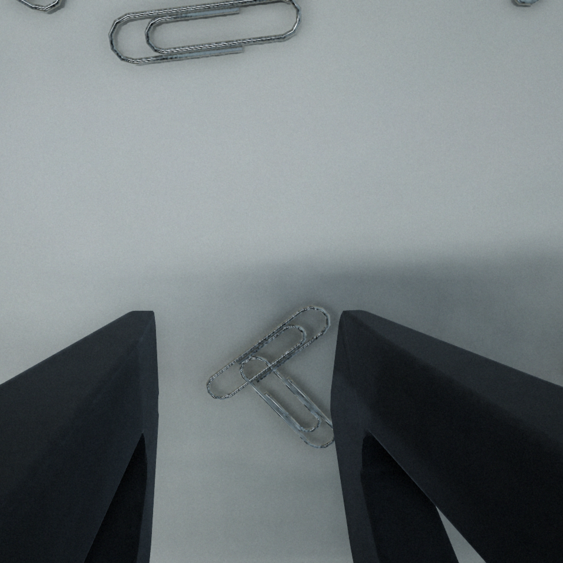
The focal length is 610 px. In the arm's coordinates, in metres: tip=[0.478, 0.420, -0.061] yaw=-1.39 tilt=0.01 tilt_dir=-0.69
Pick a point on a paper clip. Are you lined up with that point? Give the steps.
Paper clip: pixel (190, 9)
Where the gripper would land: (231, 236)
Offset right in the picture ≈ -0.007 m
Offset up in the picture ≈ 0.036 m
Picture right, in the arm's axes = (cos(yaw), sin(yaw)) = (cos(-1.39), sin(-1.39)) = (0.180, -0.984)
Picture up, in the arm's axes = (-sin(yaw), cos(yaw)) = (0.984, 0.180)
Move = offset right × picture right + offset up × picture up = -0.007 × (0.180, -0.984) + 0.036 × (0.984, 0.180) = (0.034, 0.013) m
Goal = tip + move = (0.478, 0.420) + (0.034, 0.013) = (0.512, 0.433) m
Length of the move = √(0.034² + 0.013²) = 0.036 m
Lined up (within 0.02 m)? 0.036 ≥ 0.02, so no
